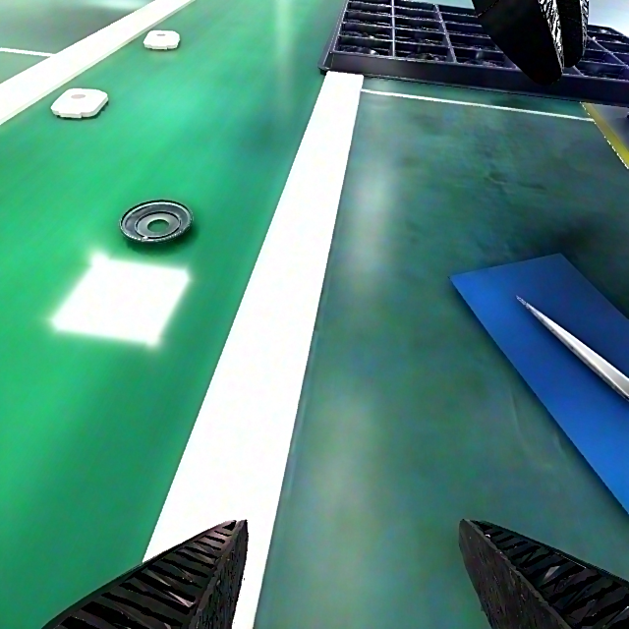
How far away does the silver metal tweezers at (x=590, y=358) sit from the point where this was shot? 197 millimeters
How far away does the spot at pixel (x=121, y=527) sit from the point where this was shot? 147 millimeters
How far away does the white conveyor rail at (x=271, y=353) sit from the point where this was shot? 195 millimeters
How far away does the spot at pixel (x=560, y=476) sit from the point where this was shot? 165 millimeters
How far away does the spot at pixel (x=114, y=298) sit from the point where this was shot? 219 millimeters
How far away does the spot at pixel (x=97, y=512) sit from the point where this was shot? 150 millimeters
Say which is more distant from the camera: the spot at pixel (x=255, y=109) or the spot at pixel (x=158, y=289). The spot at pixel (x=255, y=109)
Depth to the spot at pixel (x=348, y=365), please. 195 millimeters
